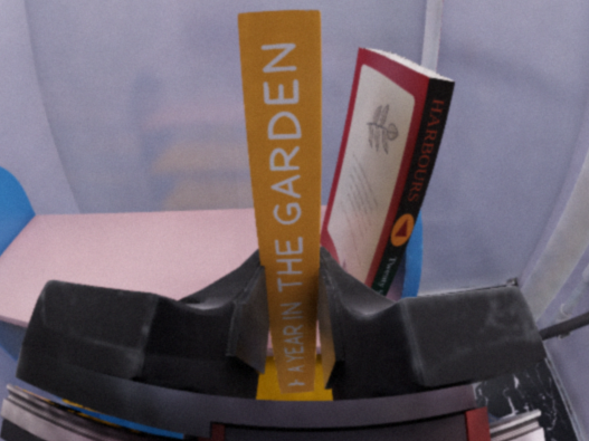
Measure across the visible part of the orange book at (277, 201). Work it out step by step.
Actual size ~ 2.1 cm
Edges: (253, 203), (320, 199)
Size in the image = sqrt((320 - 253)**2 + (203 - 199)**2) = 67 px
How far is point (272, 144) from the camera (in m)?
0.089
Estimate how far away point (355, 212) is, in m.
0.236
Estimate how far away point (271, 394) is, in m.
0.304
